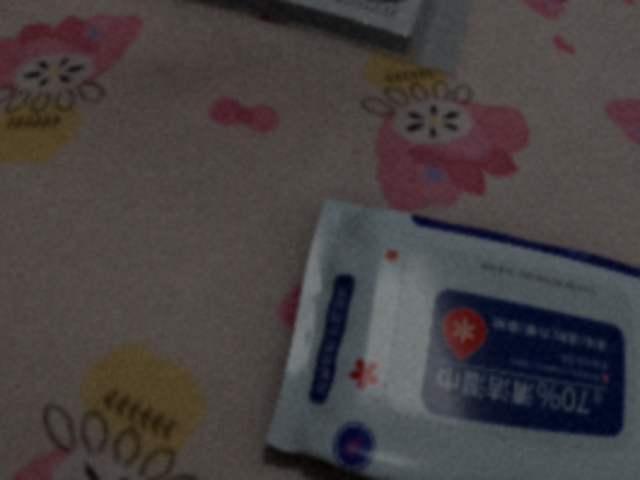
### How far is the white wet wipes pack @ <445, 341> from me, looking through this camera?
7.2 inches

### Give the depth of point <472, 355> relative to the camera.
7.1 inches

### Along the viewing direction, how far away is point <532, 372>?
7.1 inches

### distance from the white wet wipes pack @ <445, 341> to point <486, 254>?
1.5 inches

### Given 5.7 inches, is point <556, 307> nearer the camera than that? Reply YES or NO.
NO

### Along the viewing direction, how far away is point <472, 447>?
6.6 inches

### how far away is point <358, 408> from the camera in this shot
6.8 inches

### What's the range from the camera to point <486, 254>?
7.9 inches

